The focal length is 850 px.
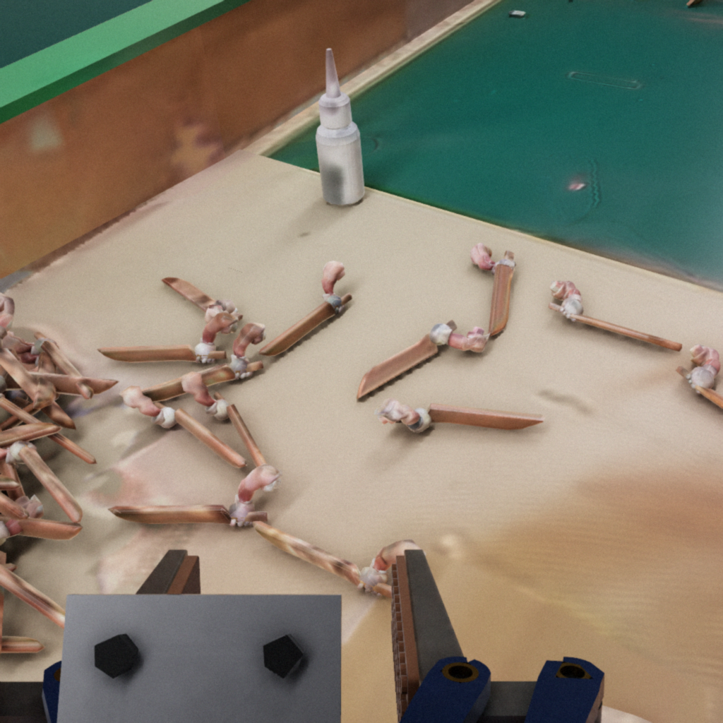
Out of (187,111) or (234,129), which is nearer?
(187,111)

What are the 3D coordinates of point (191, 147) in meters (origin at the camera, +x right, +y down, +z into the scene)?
(-0.103, -0.130, 0.515)

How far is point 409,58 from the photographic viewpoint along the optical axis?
641 mm

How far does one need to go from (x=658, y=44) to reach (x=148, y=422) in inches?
18.95

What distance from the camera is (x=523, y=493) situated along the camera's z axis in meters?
0.318

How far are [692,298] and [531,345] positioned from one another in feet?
0.273

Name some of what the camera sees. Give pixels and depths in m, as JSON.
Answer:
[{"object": "white glue bottle", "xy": [335, 143], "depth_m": 0.457}]

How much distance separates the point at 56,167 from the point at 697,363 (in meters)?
0.334

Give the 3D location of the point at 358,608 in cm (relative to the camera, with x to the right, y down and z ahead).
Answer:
(-0.1, 8.3, 28.7)

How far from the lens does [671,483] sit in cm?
31.7

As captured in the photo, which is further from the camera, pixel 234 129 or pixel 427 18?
pixel 427 18

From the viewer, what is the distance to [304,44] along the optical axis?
56.4 cm

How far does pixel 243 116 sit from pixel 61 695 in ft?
1.629

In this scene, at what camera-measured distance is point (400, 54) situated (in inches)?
25.49

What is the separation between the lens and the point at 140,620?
0.083 m

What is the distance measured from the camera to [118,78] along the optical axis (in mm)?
459

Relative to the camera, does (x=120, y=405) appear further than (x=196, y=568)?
Yes

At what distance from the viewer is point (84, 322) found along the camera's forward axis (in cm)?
42.0
